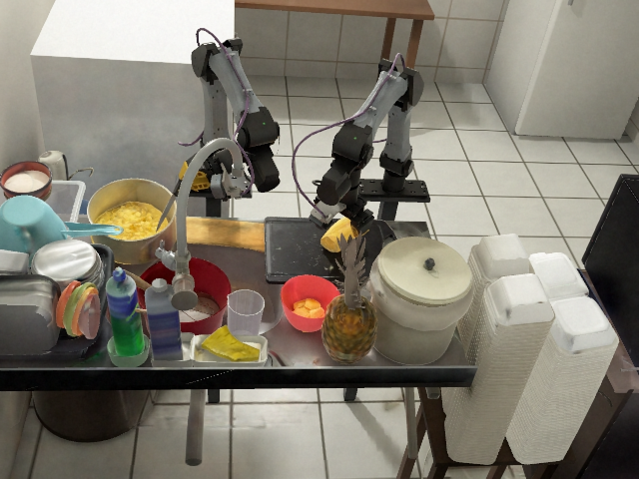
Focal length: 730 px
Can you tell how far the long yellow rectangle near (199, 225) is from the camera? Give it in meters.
1.88
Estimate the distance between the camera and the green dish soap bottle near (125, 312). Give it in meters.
1.45
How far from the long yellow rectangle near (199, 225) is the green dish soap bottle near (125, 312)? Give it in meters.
0.47
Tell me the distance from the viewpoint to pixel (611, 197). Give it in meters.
1.83
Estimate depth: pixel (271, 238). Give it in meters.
1.85
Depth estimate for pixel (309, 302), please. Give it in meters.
1.68
